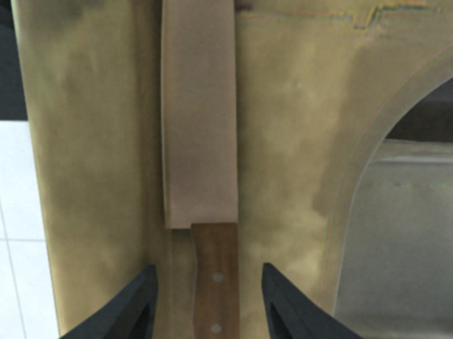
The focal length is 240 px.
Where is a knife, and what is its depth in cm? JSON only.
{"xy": [203, 94], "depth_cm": 9.4}
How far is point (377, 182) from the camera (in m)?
0.28
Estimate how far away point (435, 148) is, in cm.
17.9
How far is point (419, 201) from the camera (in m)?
0.28
